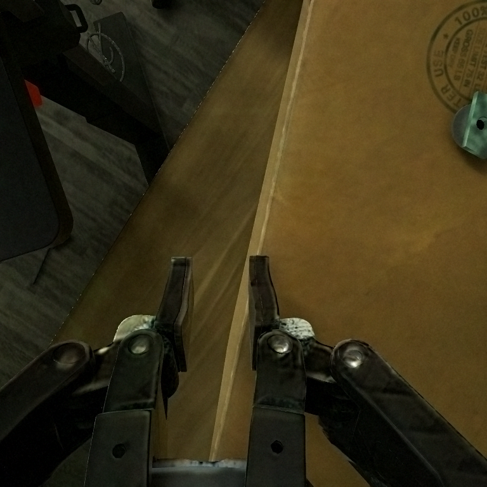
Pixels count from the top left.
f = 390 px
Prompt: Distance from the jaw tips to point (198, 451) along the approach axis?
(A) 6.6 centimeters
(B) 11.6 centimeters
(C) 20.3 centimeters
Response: (B)

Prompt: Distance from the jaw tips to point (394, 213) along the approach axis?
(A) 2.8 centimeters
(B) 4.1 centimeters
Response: (A)

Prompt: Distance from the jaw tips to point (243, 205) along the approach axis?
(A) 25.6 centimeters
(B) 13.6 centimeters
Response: (A)

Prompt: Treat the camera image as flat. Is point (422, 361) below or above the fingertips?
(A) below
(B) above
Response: (A)

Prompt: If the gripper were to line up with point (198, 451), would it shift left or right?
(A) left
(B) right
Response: (A)

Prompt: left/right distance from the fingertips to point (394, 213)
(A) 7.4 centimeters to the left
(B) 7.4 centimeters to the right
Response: (B)

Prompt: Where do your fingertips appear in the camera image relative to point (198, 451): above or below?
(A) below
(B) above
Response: (B)

